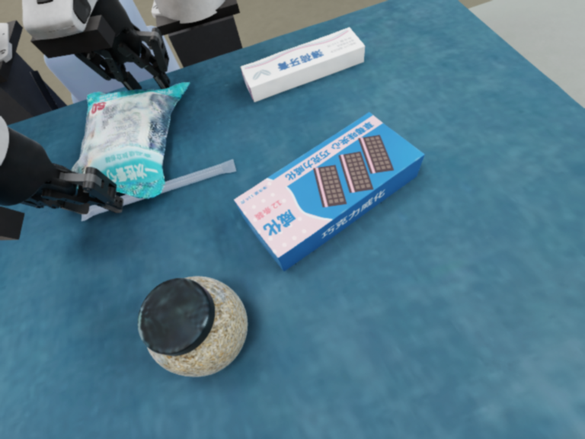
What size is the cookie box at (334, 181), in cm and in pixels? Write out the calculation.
True size ≈ 21.6 cm
Edges: (256, 237), (400, 136)
Size in the image = sqrt((400 - 256)^2 + (237 - 136)^2) = 176 px
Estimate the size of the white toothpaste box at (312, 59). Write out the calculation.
True size ≈ 19.9 cm
Edges: (246, 84), (361, 42)
Size in the image = sqrt((361 - 246)^2 + (84 - 42)^2) = 122 px
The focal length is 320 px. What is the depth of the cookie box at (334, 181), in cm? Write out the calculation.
Depth = focal length * true size / size in the image = 320 * 21.6 / 176 = 39.3 cm
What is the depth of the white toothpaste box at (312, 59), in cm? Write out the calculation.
Depth = focal length * true size / size in the image = 320 * 19.9 / 122 = 52.2 cm
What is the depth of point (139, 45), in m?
0.475
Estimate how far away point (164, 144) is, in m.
0.487
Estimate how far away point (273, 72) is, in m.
0.512
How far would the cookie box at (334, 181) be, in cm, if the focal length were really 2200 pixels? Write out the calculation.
Depth = focal length * true size / size in the image = 2200 * 21.6 / 176 = 270.0 cm
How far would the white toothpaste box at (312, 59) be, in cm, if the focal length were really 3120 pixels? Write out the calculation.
Depth = focal length * true size / size in the image = 3120 * 19.9 / 122 = 508.9 cm
